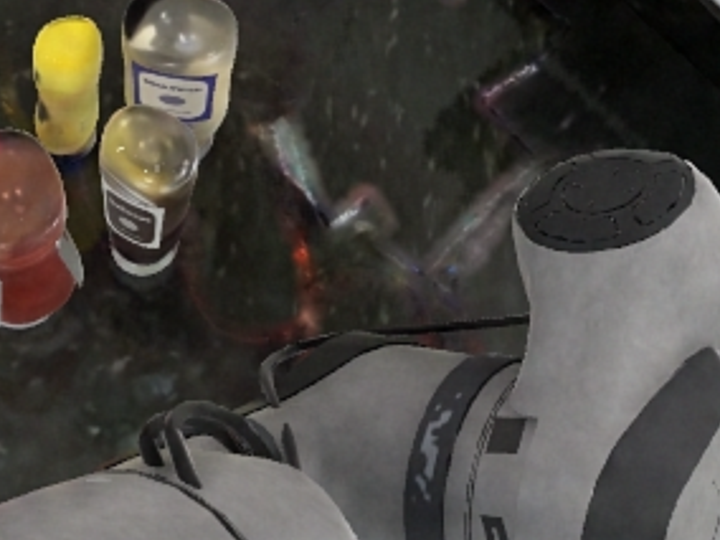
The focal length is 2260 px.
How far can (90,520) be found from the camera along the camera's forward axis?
59.7 cm

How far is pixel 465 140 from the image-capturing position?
1430 mm

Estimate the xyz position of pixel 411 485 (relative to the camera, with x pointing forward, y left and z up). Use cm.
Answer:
(83.9, -1.9, -8.0)

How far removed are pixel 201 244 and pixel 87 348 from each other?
0.10 m

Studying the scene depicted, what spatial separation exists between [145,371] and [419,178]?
21.3cm

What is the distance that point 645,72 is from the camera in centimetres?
145.9

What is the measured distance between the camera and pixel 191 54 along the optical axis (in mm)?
1265

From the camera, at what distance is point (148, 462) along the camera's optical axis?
2.126ft

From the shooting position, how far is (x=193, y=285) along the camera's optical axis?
4.517ft

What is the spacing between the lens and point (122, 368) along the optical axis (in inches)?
53.26

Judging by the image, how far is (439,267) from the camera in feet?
4.58

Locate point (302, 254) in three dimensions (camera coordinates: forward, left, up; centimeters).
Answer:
(139.1, 3.5, 0.9)

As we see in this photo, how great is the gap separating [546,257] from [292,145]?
593 millimetres

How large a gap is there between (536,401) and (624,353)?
3.7 centimetres
